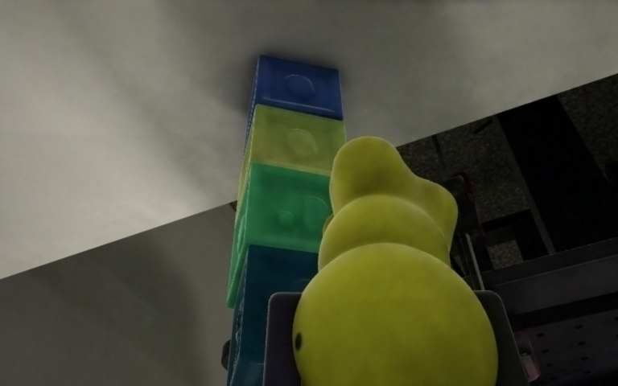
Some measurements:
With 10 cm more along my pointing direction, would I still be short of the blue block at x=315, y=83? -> yes
